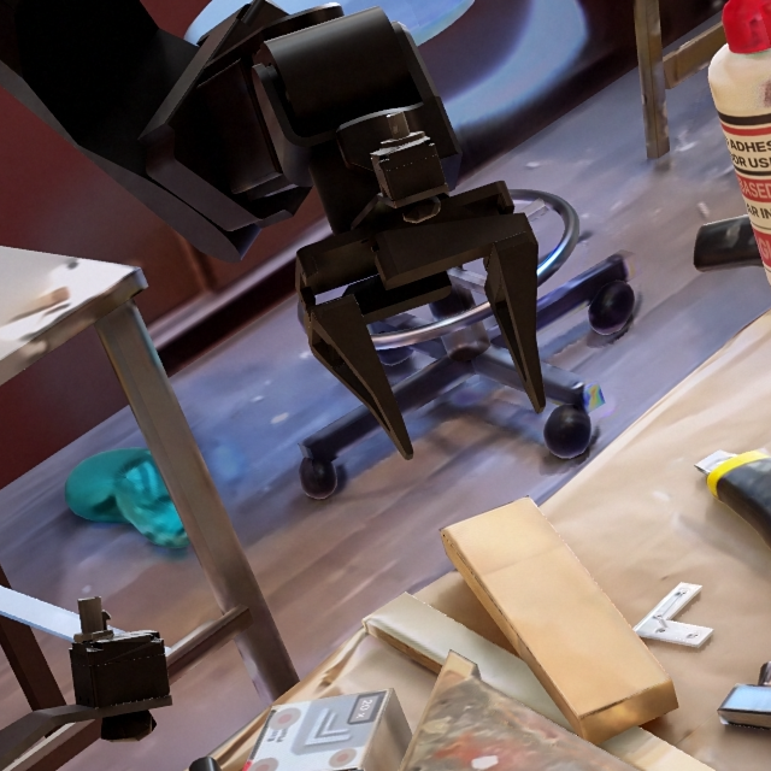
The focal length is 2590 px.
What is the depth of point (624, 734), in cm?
105.8
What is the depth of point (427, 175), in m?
1.111
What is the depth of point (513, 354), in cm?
121.0
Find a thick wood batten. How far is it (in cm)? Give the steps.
Location: (595, 659)
Endpoints: (515, 649), (600, 587)
Apparent size = √((600 - 515)² + (649 - 587)²) = 105 px
Real size ≈ 4.7 cm
Distance = focal length × real size / apparent size = 2590 × 4.7 / 105 = 115.9 cm
